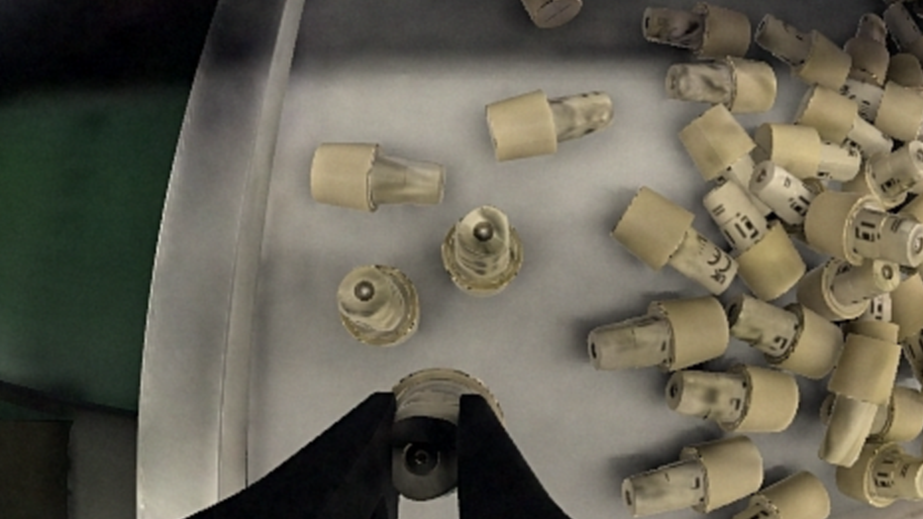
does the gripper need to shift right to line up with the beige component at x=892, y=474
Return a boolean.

True

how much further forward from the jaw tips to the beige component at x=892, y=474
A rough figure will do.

1 inch

